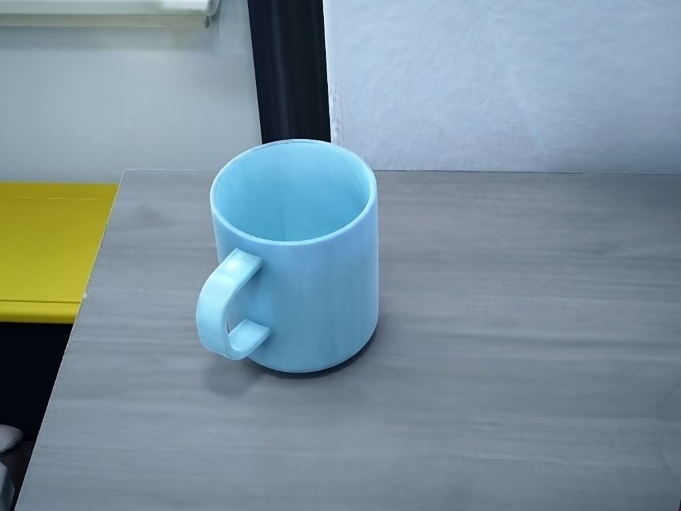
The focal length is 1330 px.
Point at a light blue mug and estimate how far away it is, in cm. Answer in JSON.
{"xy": [308, 199], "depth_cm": 80.6}
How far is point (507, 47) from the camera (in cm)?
88.3
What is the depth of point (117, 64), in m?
1.201
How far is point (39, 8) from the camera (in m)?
1.122
